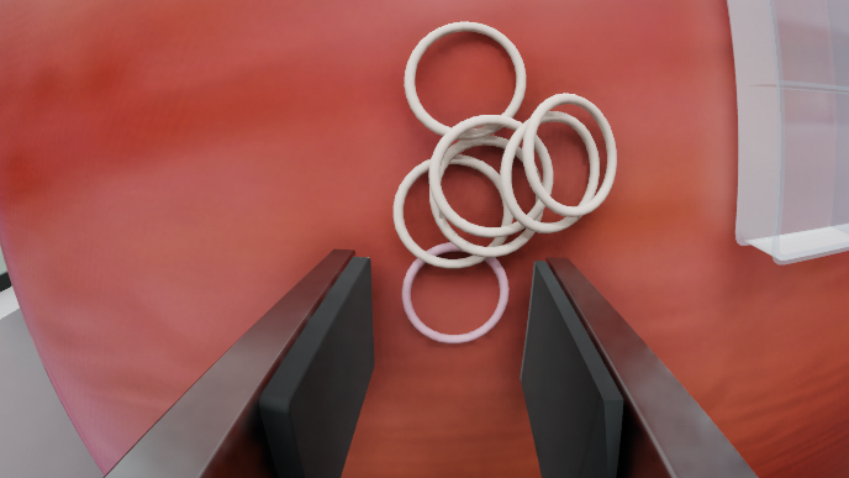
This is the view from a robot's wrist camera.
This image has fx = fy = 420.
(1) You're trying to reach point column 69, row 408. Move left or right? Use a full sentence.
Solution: To reach point column 69, row 408, the hand has to go left.
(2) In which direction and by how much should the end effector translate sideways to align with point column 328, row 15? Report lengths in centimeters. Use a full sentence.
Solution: Taken left-right from the claw, point column 328, row 15 is located 2.2 cm to the left.
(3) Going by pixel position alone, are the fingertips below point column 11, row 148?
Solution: Yes.
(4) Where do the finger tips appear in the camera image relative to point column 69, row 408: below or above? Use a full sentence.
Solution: In the camera image, the finger tips are above point column 69, row 408.
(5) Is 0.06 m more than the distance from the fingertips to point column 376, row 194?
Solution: yes
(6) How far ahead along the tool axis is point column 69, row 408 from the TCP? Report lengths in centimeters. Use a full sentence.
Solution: Only counting the approach direction, point column 69, row 408 is forward of the fingertip plane by 0.5 cm.
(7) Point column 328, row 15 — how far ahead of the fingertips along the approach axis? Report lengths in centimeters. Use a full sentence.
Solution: Only counting the approach direction, point column 328, row 15 is forward of the fingertip plane by 0.6 cm.
